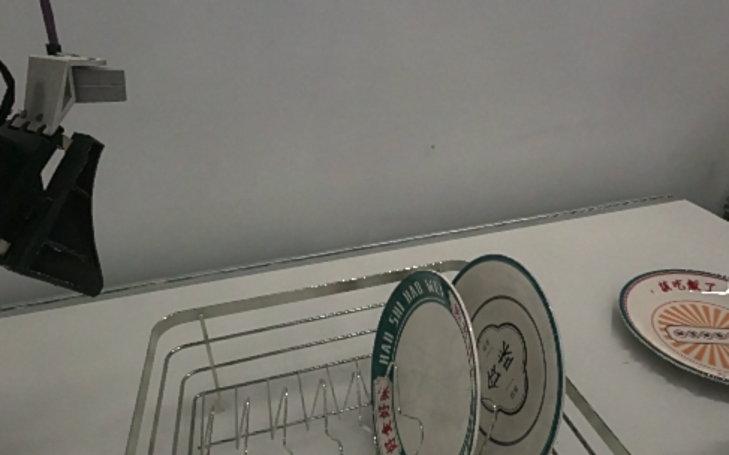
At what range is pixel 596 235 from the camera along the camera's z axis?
2.437ft

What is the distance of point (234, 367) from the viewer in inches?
21.48

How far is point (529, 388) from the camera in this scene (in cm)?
35.1

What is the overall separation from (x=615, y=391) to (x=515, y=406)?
181 millimetres

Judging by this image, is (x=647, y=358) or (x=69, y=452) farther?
(x=647, y=358)

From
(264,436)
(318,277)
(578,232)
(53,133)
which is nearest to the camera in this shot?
(53,133)

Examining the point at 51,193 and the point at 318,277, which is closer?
the point at 51,193

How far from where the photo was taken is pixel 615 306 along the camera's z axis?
0.590 meters

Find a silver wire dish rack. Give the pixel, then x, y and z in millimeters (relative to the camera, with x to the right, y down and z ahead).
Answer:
(166, 324), at (-175, 88, 449)

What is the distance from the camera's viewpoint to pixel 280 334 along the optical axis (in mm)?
589

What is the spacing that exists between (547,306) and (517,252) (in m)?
0.406

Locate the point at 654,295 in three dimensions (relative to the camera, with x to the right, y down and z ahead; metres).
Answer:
(0.369, 0.087, 0.587)

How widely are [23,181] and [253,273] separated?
16.55 inches

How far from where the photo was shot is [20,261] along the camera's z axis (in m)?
0.329

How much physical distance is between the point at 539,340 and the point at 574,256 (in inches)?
15.57

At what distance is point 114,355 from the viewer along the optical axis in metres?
0.578

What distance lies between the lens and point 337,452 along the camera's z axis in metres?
0.439

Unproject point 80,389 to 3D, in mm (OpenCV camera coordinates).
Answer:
(-297, 173, 534)
